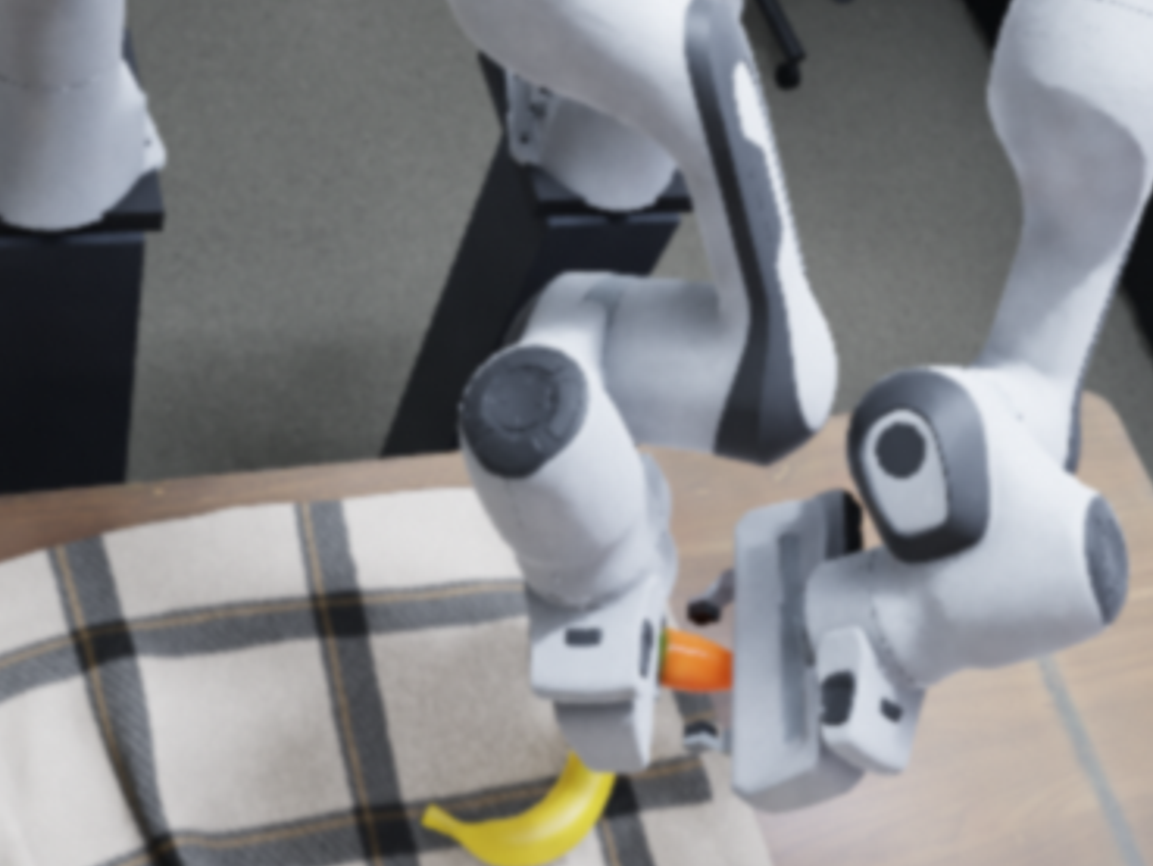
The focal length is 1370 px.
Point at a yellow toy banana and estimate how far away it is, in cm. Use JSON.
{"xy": [507, 836], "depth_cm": 92.0}
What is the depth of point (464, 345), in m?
1.523
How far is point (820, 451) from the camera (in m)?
1.238
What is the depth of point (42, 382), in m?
1.250
